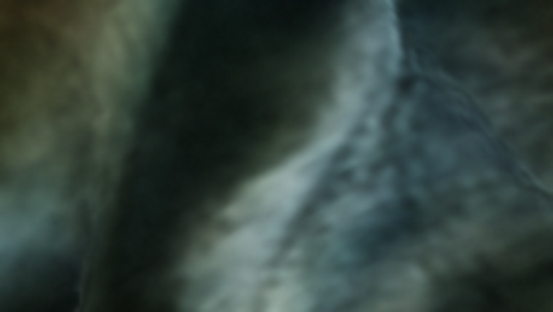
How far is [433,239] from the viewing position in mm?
181

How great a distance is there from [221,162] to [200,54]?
0.043 ft

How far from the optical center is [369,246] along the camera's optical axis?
0.181 m

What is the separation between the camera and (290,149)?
169mm

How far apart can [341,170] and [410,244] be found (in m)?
0.016

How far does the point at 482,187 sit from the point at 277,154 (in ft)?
0.085

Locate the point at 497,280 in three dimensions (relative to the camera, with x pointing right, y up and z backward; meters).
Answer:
(0.027, -0.015, -0.184)

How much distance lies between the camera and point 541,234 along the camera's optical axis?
0.589 ft

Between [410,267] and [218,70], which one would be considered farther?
[410,267]

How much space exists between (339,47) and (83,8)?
0.095ft

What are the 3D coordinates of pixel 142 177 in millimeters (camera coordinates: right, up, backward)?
(-15, -2, -166)

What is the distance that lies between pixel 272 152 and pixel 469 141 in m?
0.024

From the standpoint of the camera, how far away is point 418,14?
16.1 centimetres

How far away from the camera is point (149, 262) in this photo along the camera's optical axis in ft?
0.554

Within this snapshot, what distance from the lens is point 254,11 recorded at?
161mm

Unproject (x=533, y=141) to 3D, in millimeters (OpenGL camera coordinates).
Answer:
(30, 2, -170)

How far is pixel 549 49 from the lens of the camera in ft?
0.532

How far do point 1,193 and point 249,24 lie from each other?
34 millimetres

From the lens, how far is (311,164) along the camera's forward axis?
171mm
